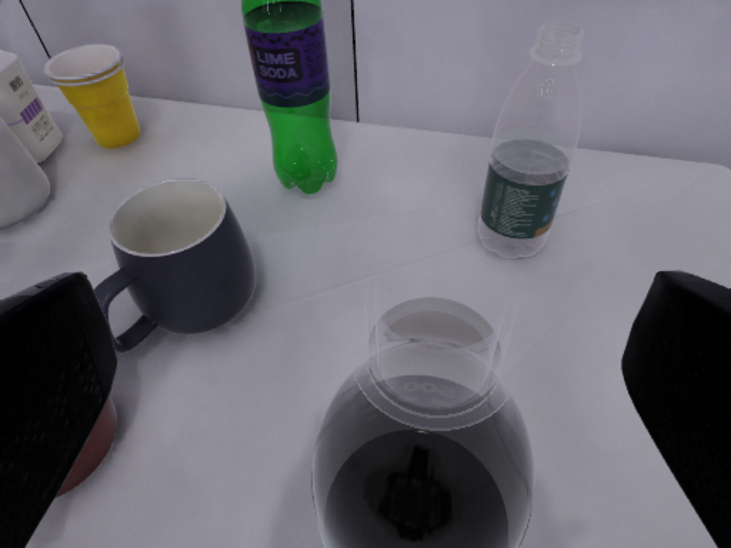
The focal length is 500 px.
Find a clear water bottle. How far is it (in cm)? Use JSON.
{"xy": [524, 150], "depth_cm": 33.5}
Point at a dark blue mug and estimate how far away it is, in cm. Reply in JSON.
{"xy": [172, 277], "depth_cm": 32.2}
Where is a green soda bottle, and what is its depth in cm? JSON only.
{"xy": [309, 144], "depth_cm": 43.6}
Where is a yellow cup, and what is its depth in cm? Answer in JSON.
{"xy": [90, 59], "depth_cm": 53.1}
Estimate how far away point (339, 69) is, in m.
0.533
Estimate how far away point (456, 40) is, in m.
0.477
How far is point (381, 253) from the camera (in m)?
0.426
